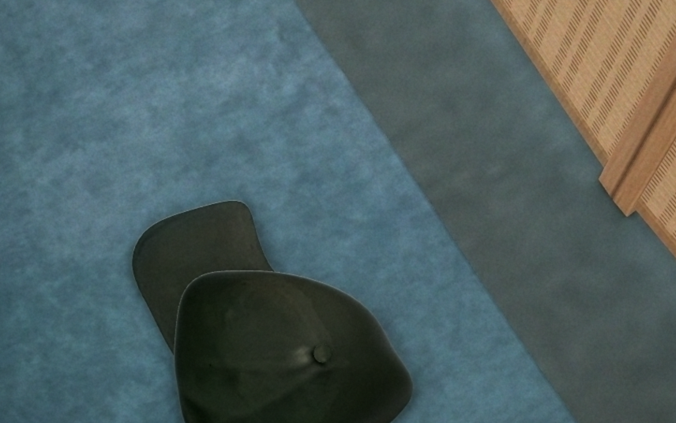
<question>I want to know how far the point at (64, 128) is from the camera.</question>
<answer>Looks like 7 feet.</answer>
<question>Please tell me the depth of the black cap @ (303, 362) as seen from the camera.</question>
<answer>Roughly 6 feet.</answer>
<question>How far into the scene is the point at (152, 160), counting from the camera?</question>
<answer>7 feet, roughly.</answer>
<question>What's the depth of the point at (244, 65) in this frame?</question>
<answer>Somewhere near 7 feet.</answer>
<question>How do the point at (438, 58) and the point at (351, 300) compare, which is closer to the camera?</question>
<answer>Should be the point at (351, 300).</answer>
<question>Tell me: the point at (536, 49) or the point at (31, 406), which is nearer the camera?</question>
<answer>That would be the point at (31, 406).</answer>
<question>I'd like to know the distance between the black cap @ (303, 362) and the point at (152, 160).</question>
<answer>1 foot or so.</answer>
